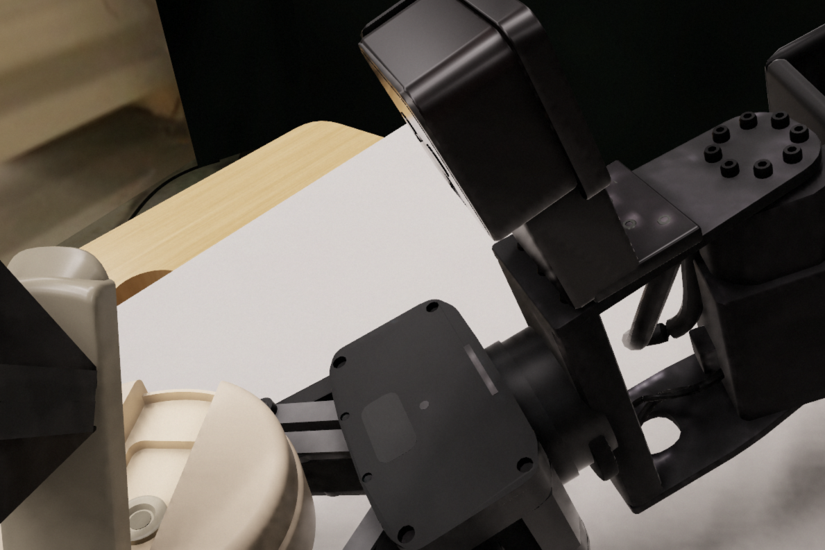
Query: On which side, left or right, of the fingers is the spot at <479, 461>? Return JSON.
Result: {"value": "right"}
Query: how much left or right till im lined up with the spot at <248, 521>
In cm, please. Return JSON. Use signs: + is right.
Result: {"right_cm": 3.5}
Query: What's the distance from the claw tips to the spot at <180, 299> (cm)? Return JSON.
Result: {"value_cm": 29.7}
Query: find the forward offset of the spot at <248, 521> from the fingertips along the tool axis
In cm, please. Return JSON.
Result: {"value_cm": 3.6}
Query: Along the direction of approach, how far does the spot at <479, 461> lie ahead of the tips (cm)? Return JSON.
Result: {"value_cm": 5.3}
